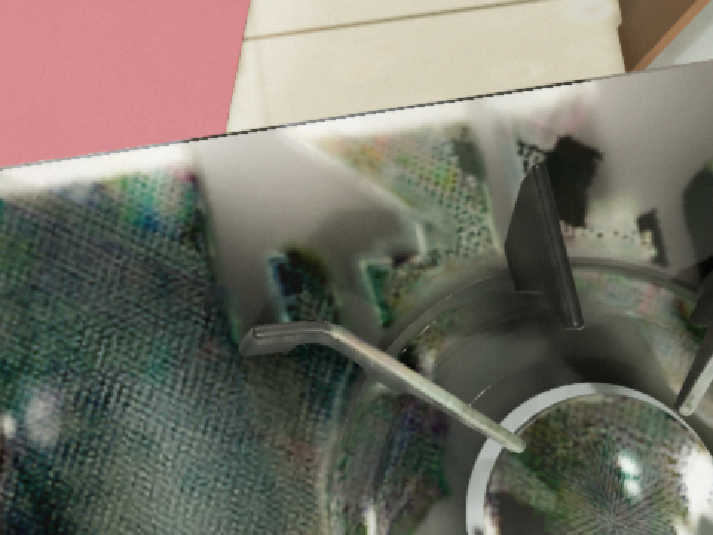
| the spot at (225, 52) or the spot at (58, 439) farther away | The spot at (225, 52). |
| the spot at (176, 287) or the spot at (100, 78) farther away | The spot at (100, 78). |
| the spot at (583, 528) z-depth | 31 cm. |
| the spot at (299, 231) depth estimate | 36 cm. |
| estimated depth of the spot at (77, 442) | 35 cm. |
